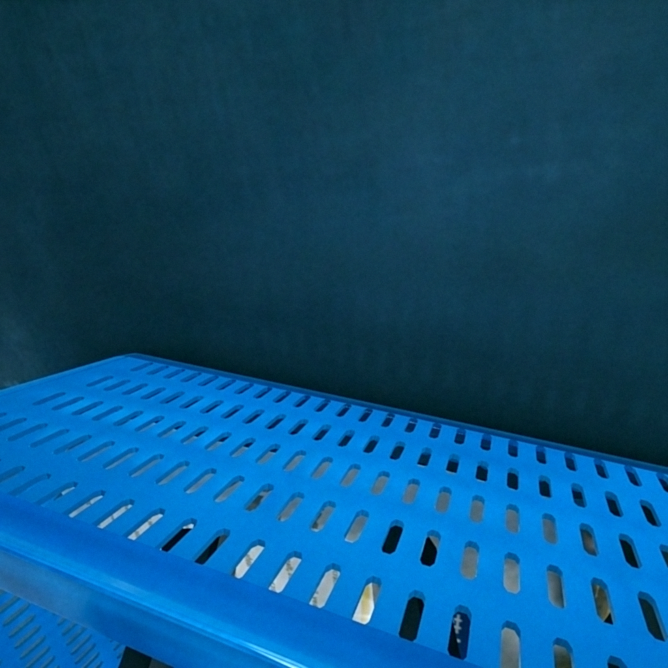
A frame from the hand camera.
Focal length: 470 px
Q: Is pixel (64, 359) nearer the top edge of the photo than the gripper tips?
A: Yes.
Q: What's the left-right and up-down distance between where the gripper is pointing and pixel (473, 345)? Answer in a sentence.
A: To line the gripper up with pixel (473, 345), it should move 2.0 inches to the right and 1.0 inches up.
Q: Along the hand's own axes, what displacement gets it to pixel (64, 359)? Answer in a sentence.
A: It's 4.6 inches to the left, 0.8 inches down and 4.3 inches forward.
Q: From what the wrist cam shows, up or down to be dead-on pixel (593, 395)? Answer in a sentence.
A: In the camera picture, the vertical way to aim at pixel (593, 395) is up.
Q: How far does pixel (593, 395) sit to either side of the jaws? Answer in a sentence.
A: For the fingers to line up with pixel (593, 395), the hand should shift 3.3 inches to the right.
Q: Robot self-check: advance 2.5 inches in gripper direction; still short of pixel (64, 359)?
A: Yes.
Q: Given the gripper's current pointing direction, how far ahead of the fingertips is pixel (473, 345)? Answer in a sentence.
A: Moving straight along its axis, the tool tip reaches the level of pixel (473, 345) after 2.0 inches.
